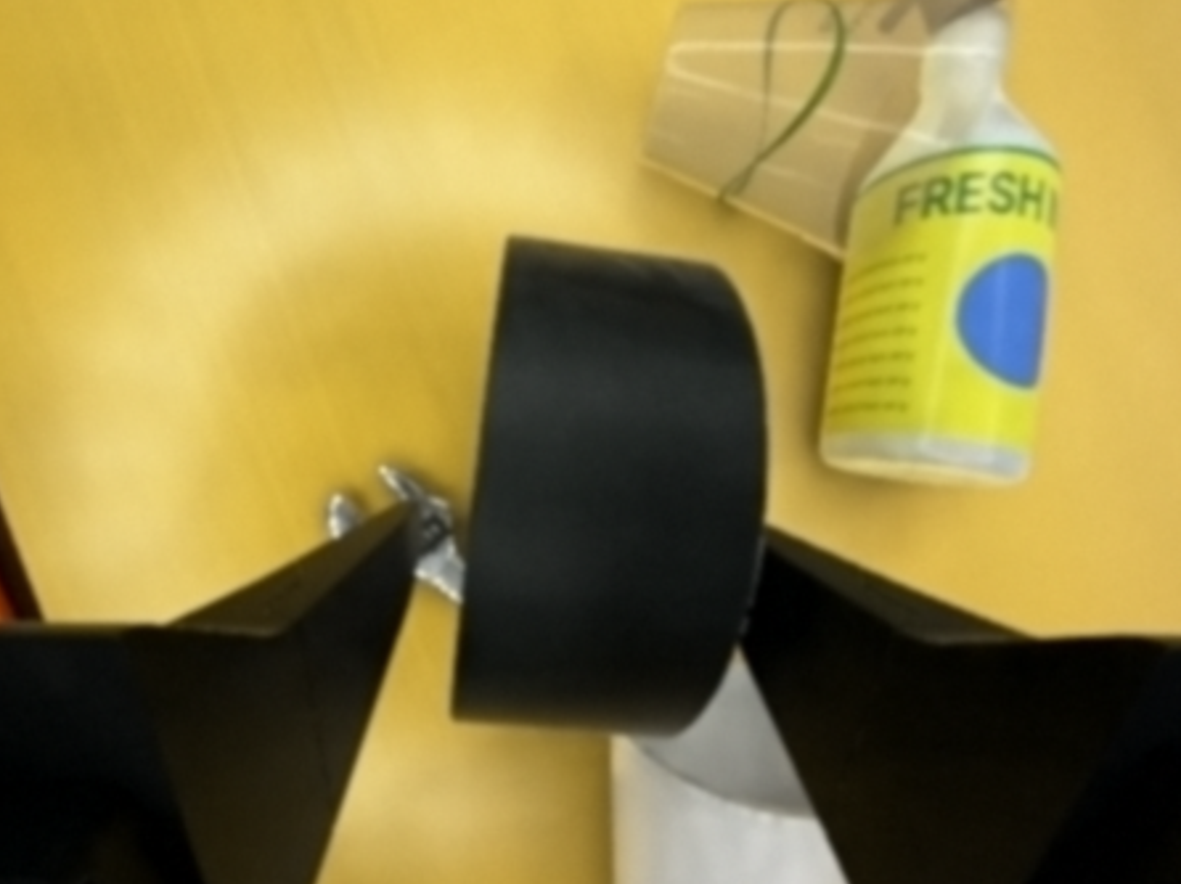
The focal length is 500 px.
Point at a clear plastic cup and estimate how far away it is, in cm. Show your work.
Pixel: (859, 96)
Edge pixels: (678, 2), (966, 143)
Size in the image = √((966 - 678)² + (143 - 2)²) = 321 px
Real size ≈ 10.4 cm
Distance from the camera = focal length × real size / size in the image = 500 × 10.4 / 321 = 16.2 cm
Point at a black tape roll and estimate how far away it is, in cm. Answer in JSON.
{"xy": [618, 353], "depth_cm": 8.7}
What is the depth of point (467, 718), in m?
0.103
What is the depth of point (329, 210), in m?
0.201
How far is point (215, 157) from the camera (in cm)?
19.6
